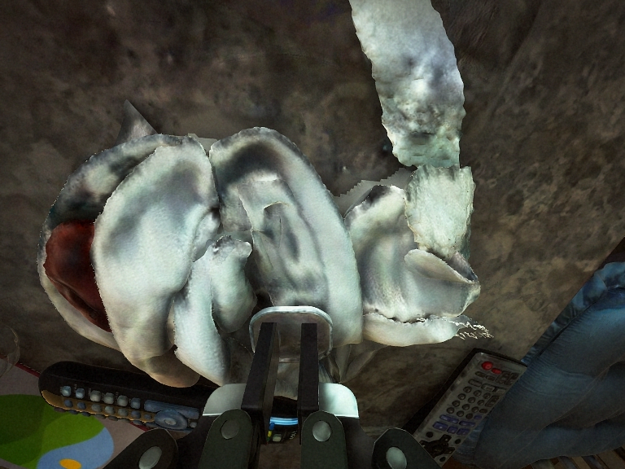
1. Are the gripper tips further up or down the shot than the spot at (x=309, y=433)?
up
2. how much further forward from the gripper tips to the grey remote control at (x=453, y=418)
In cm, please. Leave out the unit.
5.5
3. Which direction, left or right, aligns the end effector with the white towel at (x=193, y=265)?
left
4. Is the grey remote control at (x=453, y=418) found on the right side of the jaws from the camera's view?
yes
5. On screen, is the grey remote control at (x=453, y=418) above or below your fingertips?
below
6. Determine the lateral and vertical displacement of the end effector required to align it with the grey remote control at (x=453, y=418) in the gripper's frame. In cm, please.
right: 13.8, then down: 15.9
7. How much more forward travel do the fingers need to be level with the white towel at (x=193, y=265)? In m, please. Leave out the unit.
0.018
